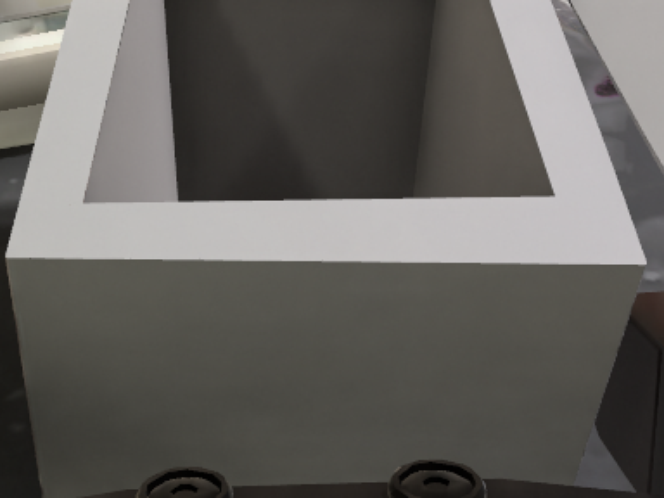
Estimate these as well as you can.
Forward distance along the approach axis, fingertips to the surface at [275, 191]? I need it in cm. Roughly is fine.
Approx. 6 centimeters.

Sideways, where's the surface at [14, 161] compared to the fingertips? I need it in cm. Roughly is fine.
Left 6 centimeters.

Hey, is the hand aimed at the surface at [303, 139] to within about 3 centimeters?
Yes.

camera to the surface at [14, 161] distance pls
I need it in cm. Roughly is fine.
Approx. 21 centimeters.

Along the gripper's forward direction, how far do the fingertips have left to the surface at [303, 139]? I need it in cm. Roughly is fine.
Approx. 6 centimeters.

